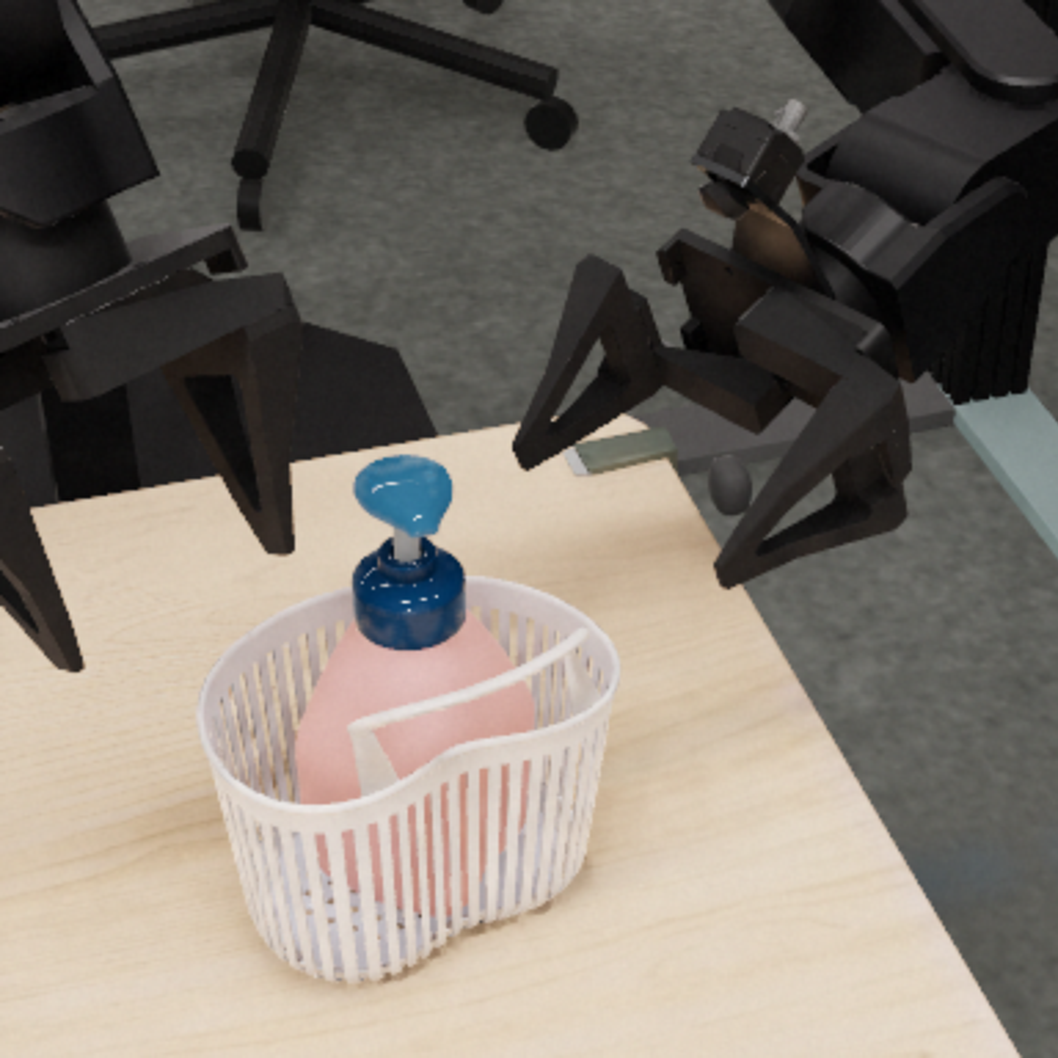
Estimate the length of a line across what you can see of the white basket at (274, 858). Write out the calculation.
True size ≈ 13.1 cm
Opposite edges: (226, 821), (611, 711)
Apparent size = √((611 − 226)² + (821 − 711)²) = 400 px
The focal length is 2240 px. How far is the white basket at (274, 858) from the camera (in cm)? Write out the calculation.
Depth = focal length × true size / apparent size = 2240 × 13.1 / 400 = 73.4 cm
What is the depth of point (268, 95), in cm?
238.0
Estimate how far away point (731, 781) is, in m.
0.857
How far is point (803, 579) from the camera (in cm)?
193.2
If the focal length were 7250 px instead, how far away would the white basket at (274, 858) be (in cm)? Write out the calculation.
Depth = focal length × true size / apparent size = 7250 × 13.1 / 400 = 237.4 cm
